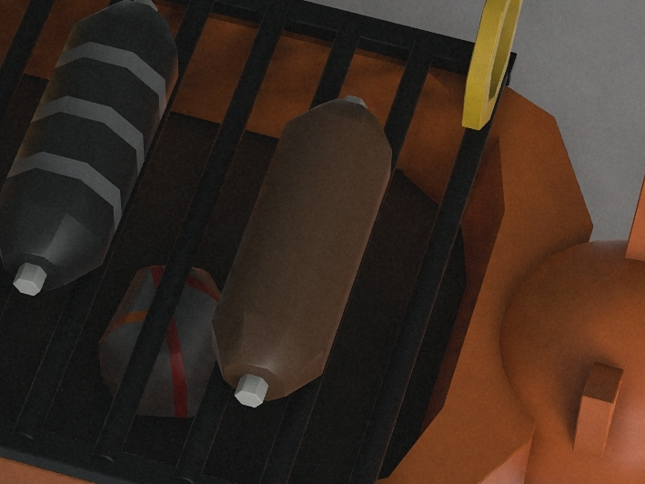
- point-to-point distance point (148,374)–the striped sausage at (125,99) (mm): 55
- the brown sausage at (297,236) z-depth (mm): 534
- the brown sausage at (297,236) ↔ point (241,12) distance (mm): 76
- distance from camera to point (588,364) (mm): 538
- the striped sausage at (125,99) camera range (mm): 553
